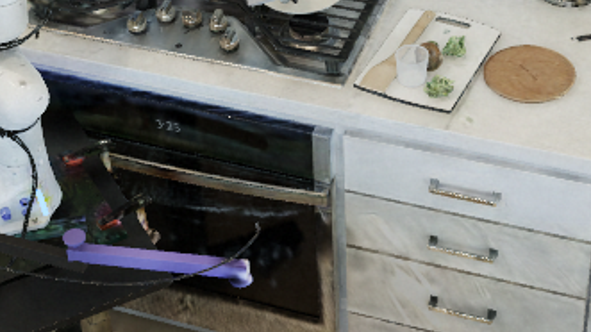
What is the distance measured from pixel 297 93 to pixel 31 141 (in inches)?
22.46

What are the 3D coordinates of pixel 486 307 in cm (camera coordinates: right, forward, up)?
(41.6, 355.2, -30.9)

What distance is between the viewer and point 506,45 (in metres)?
3.433

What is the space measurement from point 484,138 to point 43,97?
878mm

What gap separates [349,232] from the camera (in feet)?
11.638

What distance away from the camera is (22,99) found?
297.6 cm

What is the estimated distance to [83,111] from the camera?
3574 millimetres

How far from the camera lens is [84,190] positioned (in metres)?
3.365

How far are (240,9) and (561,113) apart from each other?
0.776 m

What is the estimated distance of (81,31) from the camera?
3.518m

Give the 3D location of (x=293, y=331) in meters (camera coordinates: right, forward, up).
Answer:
(-0.005, 3.817, -0.390)

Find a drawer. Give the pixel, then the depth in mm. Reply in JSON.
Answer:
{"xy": [565, 204], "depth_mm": 3276}

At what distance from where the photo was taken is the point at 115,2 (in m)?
3.526

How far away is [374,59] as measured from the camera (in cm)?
339.9
